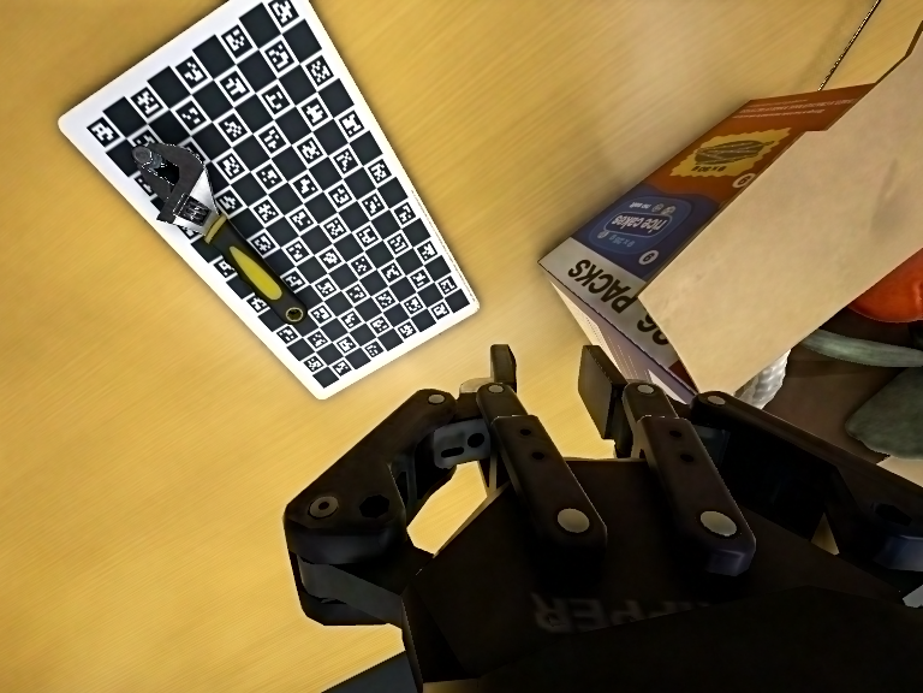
Still short of the point at (x=404, y=219) after the jaws advance 45cm straight ahead?
=> nope
Is the point at (x=149, y=374) less than 20cm from the gripper's fingertips?
=> nope
fingers to the point at (x=770, y=170) how far
=> 11.8cm, roughly.
Check whether the point at (x=404, y=219) lies right of the TCP.
=> nope
